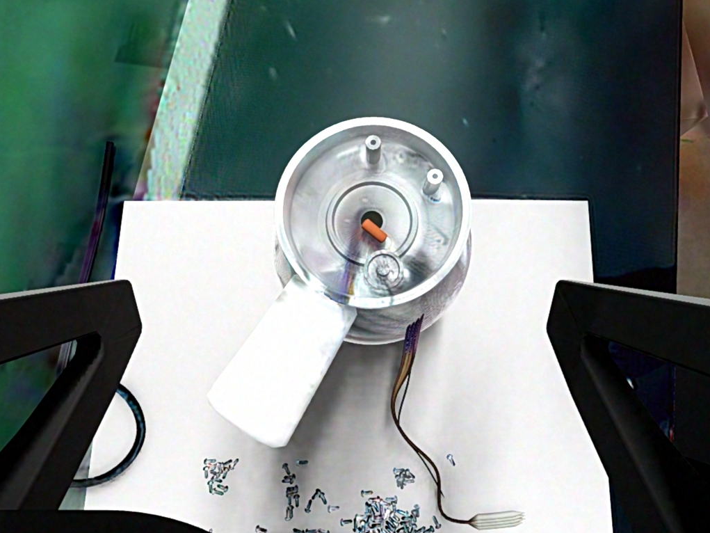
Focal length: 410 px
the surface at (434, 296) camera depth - 18.9cm
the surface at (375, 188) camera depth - 18.6cm
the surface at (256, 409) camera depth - 15.7cm
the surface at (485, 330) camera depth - 28.5cm
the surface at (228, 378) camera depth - 16.1cm
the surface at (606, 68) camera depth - 32.4cm
